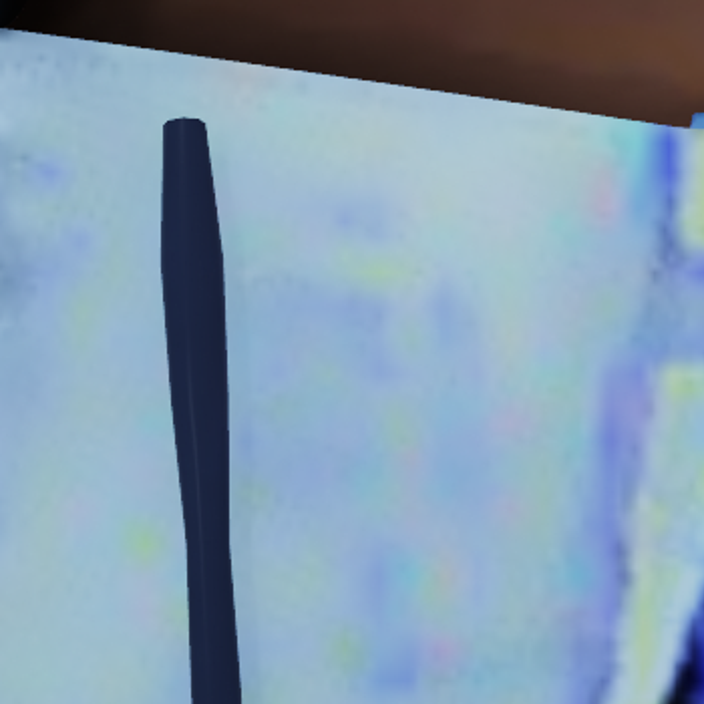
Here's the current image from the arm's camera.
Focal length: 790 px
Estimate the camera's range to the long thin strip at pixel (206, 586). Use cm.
10.3
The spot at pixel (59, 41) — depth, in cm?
11.0
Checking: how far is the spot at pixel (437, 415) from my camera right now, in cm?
11.6
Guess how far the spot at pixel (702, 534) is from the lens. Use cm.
12.0
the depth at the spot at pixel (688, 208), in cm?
12.2
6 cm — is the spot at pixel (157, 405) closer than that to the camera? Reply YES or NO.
NO
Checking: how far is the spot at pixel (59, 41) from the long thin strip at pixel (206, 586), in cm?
8.0
